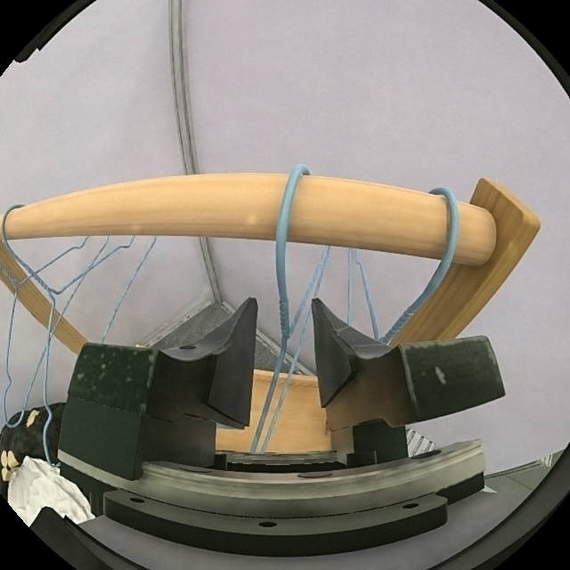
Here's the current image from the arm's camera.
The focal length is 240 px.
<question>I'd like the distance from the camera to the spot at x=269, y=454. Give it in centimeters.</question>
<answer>9.0</answer>
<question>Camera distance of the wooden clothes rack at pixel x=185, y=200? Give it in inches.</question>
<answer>3.5</answer>
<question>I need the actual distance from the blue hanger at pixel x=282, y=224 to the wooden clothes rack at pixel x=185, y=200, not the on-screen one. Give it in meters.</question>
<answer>0.042</answer>
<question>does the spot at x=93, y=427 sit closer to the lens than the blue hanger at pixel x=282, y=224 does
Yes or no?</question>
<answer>yes</answer>
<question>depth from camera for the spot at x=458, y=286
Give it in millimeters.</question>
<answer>108</answer>
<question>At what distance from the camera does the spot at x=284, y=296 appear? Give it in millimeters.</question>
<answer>111</answer>
